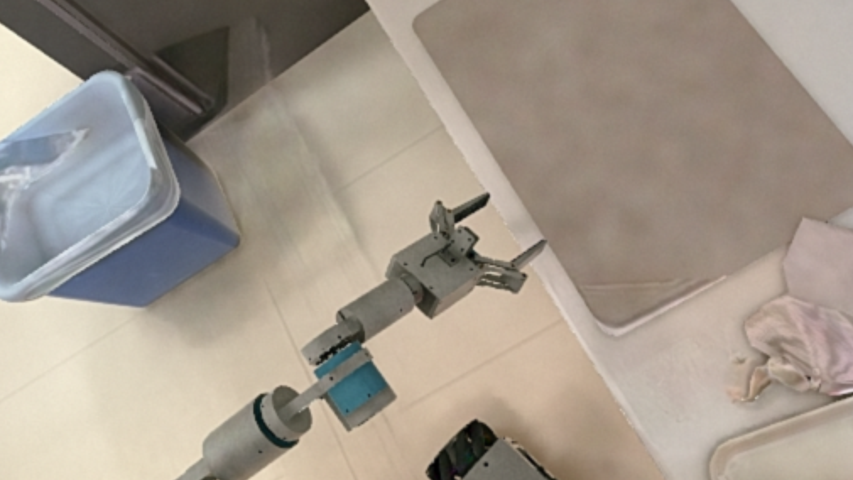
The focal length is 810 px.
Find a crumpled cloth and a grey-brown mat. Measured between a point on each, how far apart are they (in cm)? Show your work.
Crumpled cloth: at (845, 274), depth ~ 102.0 cm
Grey-brown mat: at (610, 17), depth ~ 121.1 cm
Gap across the image ~ 44.4 cm
Depth gap = 121.1 - 102.0 = 19.1 cm
Straight-line distance = sqrt(gap across the image**2 + depth gap**2) = sqrt(44.4**2 + 19.1**2) = 48.3 cm
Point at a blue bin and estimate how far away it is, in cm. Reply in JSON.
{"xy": [129, 217], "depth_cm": 174.6}
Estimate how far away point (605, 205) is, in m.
1.148
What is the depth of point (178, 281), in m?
2.248
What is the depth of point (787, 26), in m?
1.129
